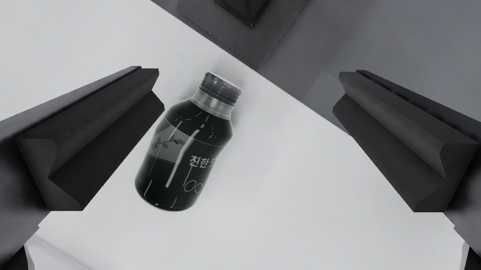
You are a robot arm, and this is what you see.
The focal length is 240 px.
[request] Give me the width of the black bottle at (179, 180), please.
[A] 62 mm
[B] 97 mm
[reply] [A]
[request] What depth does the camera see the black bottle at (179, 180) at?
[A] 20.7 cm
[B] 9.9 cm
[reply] [A]
